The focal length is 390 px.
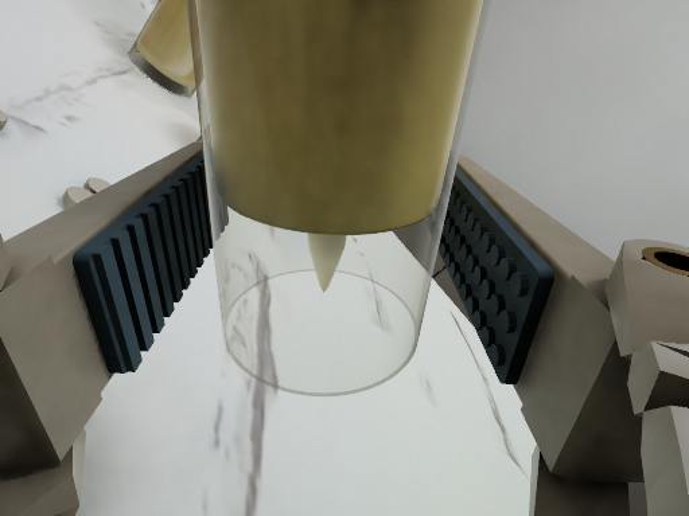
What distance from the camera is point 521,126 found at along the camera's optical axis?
4.503 feet

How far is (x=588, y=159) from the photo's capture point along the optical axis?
50.58 inches

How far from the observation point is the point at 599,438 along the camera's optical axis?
4.2cm

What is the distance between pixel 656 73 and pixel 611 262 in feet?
5.19

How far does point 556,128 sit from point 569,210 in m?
0.28

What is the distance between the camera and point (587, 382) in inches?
1.59

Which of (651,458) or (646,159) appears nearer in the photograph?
(651,458)

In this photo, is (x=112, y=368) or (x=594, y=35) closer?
(x=112, y=368)

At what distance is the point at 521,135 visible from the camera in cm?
137.3

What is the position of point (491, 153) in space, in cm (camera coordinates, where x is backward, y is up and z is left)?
(-141.8, 37.8, -53.4)

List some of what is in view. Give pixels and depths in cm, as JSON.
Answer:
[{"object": "cream led candle", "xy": [303, 281], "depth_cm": 6.9}]

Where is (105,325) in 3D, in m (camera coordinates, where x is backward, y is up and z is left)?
(-0.050, -0.009, 0.030)

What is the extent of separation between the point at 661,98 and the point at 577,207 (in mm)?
387

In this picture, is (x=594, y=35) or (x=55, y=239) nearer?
(x=55, y=239)

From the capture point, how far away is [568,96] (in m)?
1.31

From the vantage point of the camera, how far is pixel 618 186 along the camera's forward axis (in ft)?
4.10

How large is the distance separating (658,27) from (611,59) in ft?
0.46

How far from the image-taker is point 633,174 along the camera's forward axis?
123.2 centimetres
